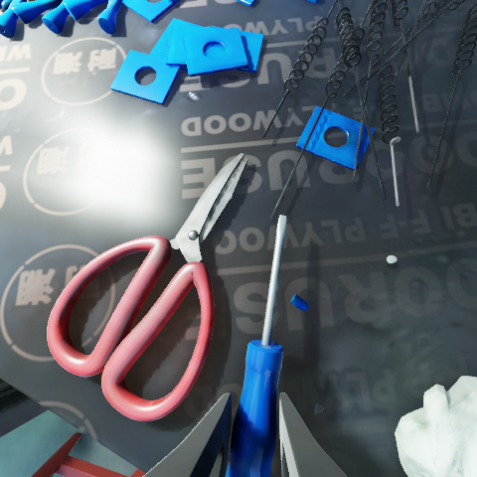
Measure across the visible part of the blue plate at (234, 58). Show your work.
Real size ≈ 4.1 cm
Opposite edges: (184, 56), (243, 46)
Apparent size = √((243 − 184)² + (56 − 46)²) = 60 px
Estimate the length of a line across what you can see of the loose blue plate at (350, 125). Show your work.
Real size ≈ 3.0 cm
Opposite edges: (314, 129), (357, 147)
Apparent size = √((357 − 314)² + (147 − 129)²) = 47 px
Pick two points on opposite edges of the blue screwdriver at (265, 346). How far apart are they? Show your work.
Real size ≈ 1.5 cm
Opposite edges: (247, 344), (283, 349)
Apparent size = √((283 − 247)² + (349 − 344)²) = 36 px
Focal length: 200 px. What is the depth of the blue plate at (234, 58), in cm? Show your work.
Depth = focal length × real size ÷ apparent size = 200 × 4.1 ÷ 60 = 13.7 cm
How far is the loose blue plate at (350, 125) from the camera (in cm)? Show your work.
Depth = focal length × real size ÷ apparent size = 200 × 3.0 ÷ 47 = 12.8 cm
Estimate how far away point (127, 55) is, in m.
0.145
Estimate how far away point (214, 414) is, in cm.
6.7
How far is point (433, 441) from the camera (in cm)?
8.3
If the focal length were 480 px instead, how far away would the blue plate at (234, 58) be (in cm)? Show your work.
Depth = focal length × real size ÷ apparent size = 480 × 4.1 ÷ 60 = 32.8 cm
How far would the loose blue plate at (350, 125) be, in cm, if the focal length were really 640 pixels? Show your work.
Depth = focal length × real size ÷ apparent size = 640 × 3.0 ÷ 47 = 40.9 cm
